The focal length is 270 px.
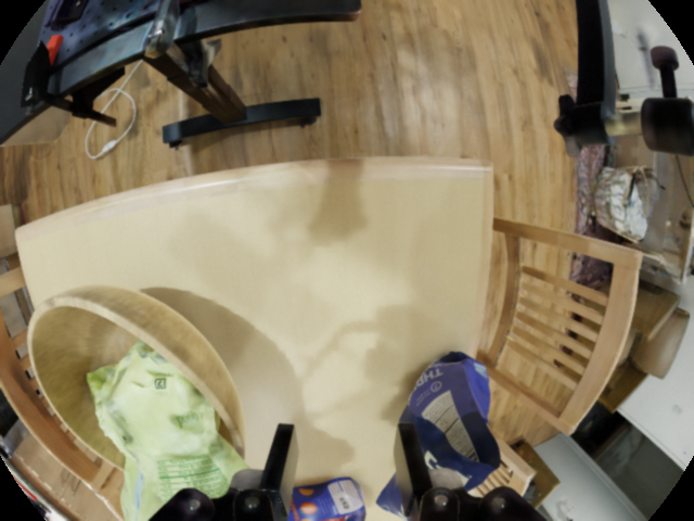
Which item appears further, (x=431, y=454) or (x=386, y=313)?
(x=386, y=313)

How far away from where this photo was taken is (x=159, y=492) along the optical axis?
141 mm

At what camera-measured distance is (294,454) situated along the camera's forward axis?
94mm

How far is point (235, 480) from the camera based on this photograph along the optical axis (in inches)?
2.71

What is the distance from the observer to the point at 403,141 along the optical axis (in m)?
1.03

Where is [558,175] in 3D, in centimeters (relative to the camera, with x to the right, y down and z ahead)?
(122.5, -49.2, 120.0)

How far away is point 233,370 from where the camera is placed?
12.61 inches

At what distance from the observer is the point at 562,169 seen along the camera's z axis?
1195 millimetres

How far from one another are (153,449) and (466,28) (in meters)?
1.69

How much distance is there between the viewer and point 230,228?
27.4cm

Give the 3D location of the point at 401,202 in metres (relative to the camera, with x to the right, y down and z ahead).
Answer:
(0.061, -0.064, 0.296)

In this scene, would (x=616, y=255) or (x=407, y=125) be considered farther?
(x=407, y=125)

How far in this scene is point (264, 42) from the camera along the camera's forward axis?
2.692ft

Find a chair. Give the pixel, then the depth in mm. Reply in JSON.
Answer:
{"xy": [575, 410], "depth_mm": 420}

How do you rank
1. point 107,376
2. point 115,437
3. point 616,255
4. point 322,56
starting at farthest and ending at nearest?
point 322,56, point 616,255, point 107,376, point 115,437

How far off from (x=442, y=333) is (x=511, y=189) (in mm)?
1158

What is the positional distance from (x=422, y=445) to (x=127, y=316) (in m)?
0.27

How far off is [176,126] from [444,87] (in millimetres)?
1103
